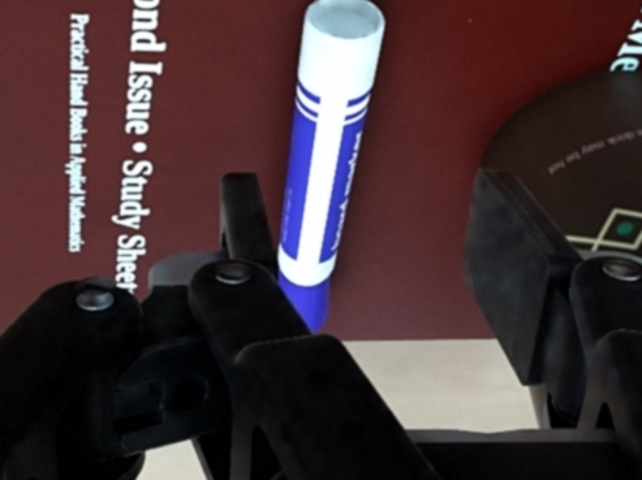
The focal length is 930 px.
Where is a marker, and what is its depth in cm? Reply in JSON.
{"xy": [306, 236], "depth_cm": 26.1}
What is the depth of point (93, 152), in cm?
25.3
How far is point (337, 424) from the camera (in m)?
0.090
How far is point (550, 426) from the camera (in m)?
0.132
